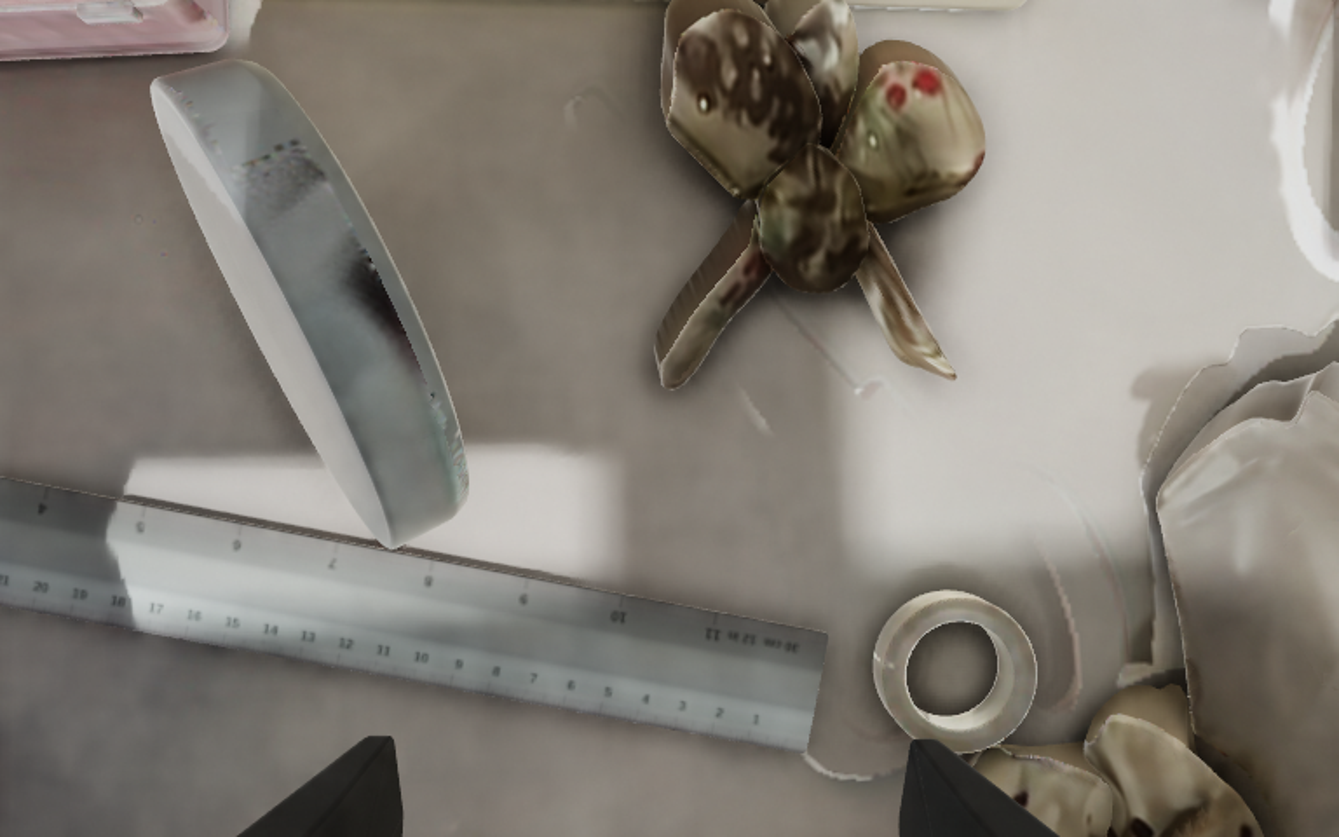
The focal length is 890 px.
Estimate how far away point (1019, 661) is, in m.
0.230
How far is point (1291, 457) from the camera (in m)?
0.217
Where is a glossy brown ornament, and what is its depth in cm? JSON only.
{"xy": [917, 149], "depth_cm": 23.3}
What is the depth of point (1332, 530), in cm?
21.4
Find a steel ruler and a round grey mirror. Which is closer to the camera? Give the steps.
Steel ruler: at (577, 635), depth ≈ 23.5 cm
Round grey mirror: at (286, 178), depth ≈ 14.1 cm
Compare the depths: 14.1 < 23.5
Closer: round grey mirror
